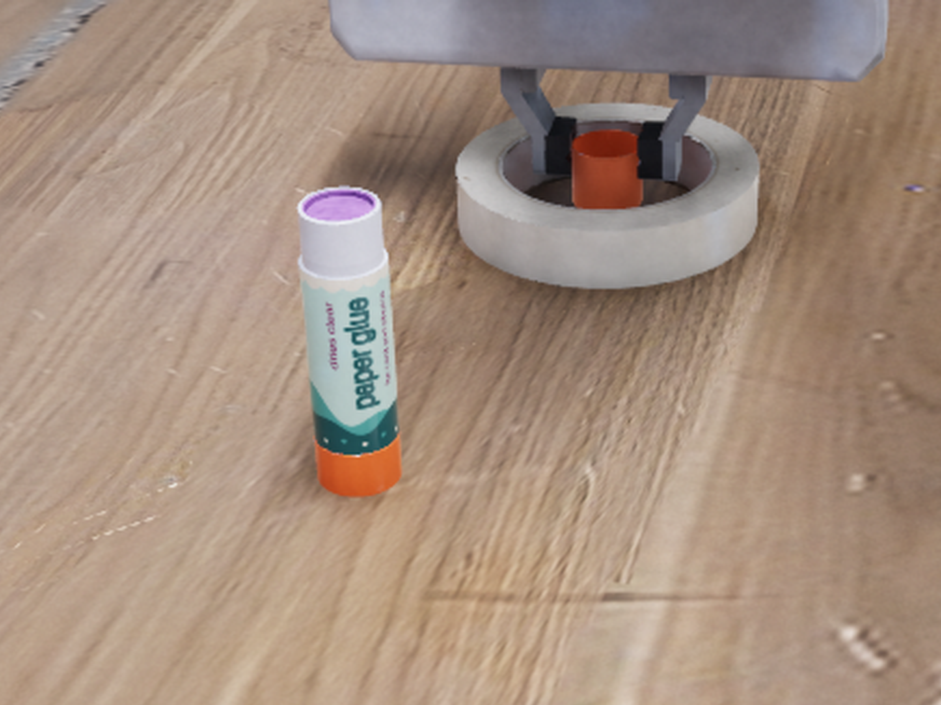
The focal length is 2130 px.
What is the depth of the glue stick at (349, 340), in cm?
66.9
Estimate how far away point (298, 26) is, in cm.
100.5
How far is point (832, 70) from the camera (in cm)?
74.9
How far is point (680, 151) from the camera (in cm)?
80.5
